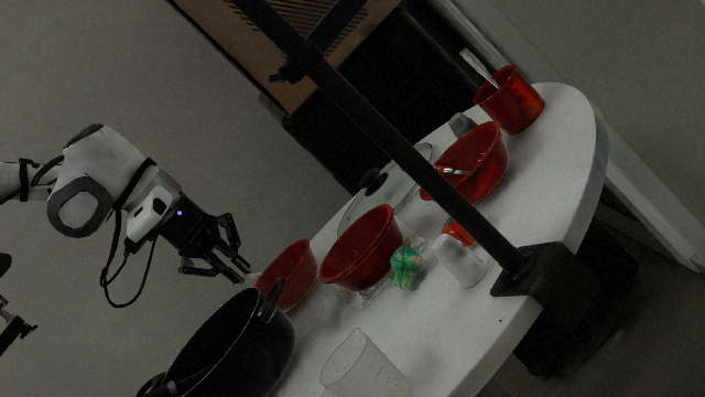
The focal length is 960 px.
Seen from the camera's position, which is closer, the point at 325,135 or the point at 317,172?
the point at 325,135

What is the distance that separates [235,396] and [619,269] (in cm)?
111.2

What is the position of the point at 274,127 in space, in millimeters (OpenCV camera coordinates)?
(-217, -199, 2688)

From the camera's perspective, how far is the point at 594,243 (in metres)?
2.214

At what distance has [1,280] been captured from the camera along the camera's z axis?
8.715 ft

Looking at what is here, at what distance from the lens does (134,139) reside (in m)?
2.634

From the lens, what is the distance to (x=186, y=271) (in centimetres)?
154.4

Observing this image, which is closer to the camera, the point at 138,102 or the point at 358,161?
the point at 358,161

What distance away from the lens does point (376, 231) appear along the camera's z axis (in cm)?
158.5

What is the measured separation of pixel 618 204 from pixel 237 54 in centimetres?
104.0

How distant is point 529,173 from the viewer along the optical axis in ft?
4.497

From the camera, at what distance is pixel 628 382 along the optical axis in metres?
2.105

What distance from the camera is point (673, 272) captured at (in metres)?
2.267

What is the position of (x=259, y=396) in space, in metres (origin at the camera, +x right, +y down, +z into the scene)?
(-0.145, 0.308, 1.498)

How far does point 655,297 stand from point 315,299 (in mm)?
962

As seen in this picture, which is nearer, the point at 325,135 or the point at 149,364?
the point at 325,135

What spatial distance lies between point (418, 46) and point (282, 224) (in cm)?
88.0
